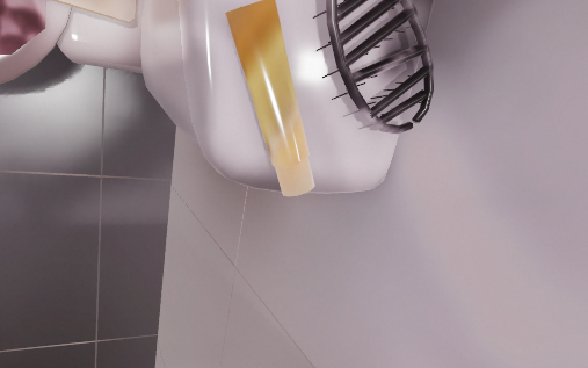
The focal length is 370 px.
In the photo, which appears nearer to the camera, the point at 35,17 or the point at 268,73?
the point at 268,73

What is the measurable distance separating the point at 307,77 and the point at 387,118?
5.7cm

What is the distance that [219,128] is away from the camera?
0.22 metres

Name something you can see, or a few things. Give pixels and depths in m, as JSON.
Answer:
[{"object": "small yellow tube", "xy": [251, 26], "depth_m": 0.202}]

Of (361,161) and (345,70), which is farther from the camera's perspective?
(361,161)

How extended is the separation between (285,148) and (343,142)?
0.06 metres

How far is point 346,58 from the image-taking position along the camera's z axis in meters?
0.23

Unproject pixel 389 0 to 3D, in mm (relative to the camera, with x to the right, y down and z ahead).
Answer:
(49, -100, 228)

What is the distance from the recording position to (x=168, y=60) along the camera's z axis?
289 millimetres

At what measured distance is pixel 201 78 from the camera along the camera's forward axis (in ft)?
0.68

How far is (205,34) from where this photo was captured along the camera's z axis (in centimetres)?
20.1

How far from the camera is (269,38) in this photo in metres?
0.21

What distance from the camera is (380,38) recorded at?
232 millimetres

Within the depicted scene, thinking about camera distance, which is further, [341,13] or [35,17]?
[35,17]

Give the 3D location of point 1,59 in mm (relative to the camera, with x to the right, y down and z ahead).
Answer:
(-350, -150, 413)

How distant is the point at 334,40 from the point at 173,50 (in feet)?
0.40

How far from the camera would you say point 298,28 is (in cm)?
22.6

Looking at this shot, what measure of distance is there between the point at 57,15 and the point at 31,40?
0.04 metres
